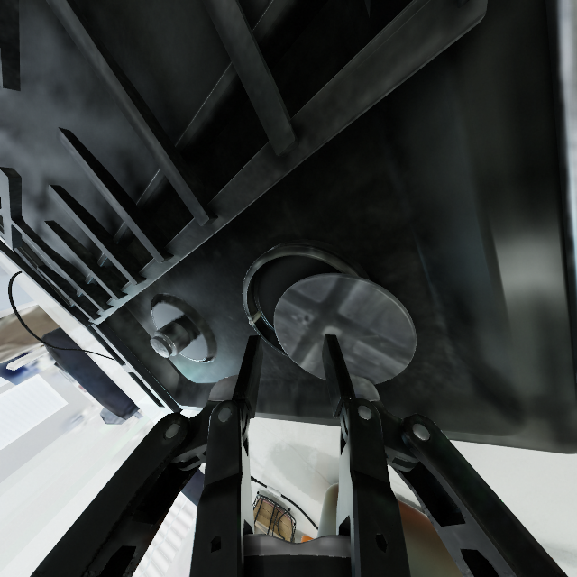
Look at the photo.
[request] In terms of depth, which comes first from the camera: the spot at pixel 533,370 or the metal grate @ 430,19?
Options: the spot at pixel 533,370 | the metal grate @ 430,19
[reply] the metal grate @ 430,19
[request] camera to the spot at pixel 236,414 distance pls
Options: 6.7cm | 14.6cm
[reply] 6.7cm
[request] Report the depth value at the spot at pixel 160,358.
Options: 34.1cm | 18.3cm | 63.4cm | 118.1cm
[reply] 34.1cm
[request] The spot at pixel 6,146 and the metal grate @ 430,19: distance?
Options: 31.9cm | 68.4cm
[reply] 31.9cm
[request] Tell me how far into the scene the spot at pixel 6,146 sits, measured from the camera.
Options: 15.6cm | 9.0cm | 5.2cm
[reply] 15.6cm
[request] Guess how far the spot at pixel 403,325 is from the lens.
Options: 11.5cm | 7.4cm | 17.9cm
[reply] 11.5cm
